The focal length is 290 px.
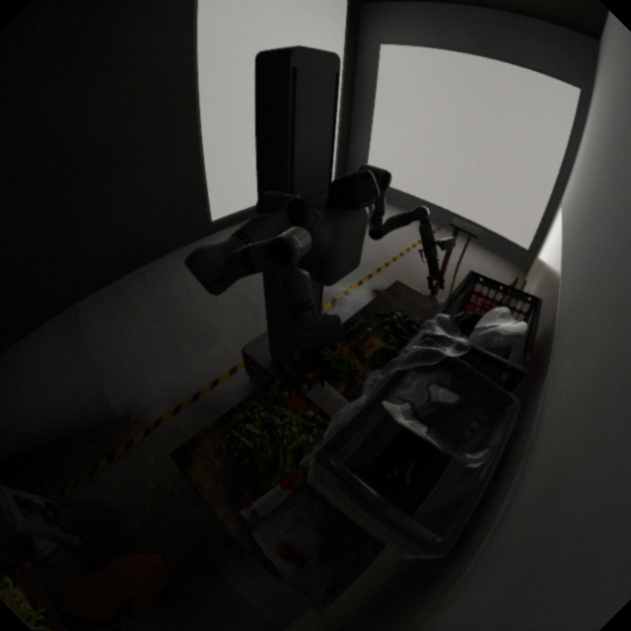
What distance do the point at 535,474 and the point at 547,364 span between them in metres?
0.422

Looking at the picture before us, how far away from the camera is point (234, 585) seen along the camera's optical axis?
90.8cm

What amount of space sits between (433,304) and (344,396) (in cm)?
64.9

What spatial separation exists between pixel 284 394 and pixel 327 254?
457mm

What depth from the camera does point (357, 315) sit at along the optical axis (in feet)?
3.879

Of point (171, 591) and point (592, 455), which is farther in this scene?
point (171, 591)

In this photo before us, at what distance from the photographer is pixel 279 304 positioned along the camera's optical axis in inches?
47.47

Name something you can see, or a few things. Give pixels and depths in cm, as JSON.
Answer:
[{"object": "translucent plastic bag", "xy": [499, 337], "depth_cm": 77.3}, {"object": "plastic lined crate", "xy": [439, 401], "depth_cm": 62.1}]

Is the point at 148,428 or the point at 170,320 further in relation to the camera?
the point at 170,320

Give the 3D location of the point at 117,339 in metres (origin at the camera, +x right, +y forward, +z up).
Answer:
(-1.552, 1.928, -0.190)

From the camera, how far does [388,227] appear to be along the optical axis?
113.3 cm

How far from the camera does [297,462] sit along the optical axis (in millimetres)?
718

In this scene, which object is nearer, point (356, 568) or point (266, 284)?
point (356, 568)

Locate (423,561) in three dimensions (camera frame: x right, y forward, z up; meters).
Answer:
(0.259, 0.491, -0.589)

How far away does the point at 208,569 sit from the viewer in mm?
948

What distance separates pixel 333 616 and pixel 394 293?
51.94 inches

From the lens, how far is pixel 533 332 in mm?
746

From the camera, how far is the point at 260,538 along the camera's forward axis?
0.571 m
